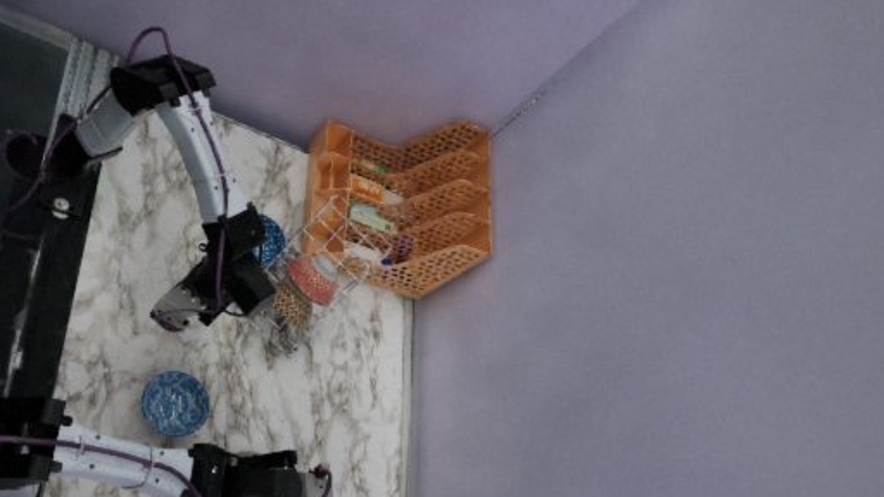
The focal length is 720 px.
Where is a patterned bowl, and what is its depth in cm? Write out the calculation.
Position in the image: (175, 409)
Endpoints: (141, 403), (208, 403)
Span in the image = 208 - 141 = 67 px
True span ≈ 11.5 cm
Distance = focal length * true span / span in the image = 720 * 11.5 / 67 = 123.6 cm
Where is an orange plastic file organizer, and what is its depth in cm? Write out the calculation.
Position in the image: (467, 242)
Endpoints: (304, 207), (490, 210)
Span in the image = sqrt((490 - 304)^2 + (210 - 207)^2) = 186 px
True span ≈ 41.4 cm
Distance = focal length * true span / span in the image = 720 * 41.4 / 186 = 160.3 cm
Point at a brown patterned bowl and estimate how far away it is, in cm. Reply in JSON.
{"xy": [301, 306], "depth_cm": 140.2}
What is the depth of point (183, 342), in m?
1.385
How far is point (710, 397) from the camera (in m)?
1.040
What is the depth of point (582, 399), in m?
1.246
